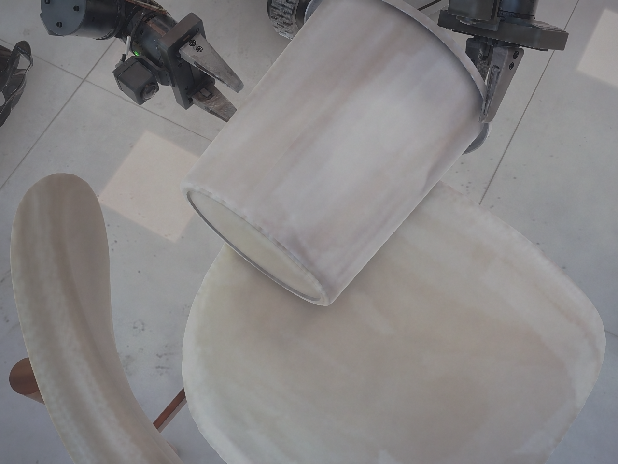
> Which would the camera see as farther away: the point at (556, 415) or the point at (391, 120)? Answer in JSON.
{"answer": "point at (556, 415)"}
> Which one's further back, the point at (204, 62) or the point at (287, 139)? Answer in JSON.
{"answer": "point at (204, 62)"}
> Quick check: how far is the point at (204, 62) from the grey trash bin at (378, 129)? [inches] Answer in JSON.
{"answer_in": 7.8}
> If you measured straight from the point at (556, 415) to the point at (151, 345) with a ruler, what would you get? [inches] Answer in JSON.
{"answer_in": 27.4}
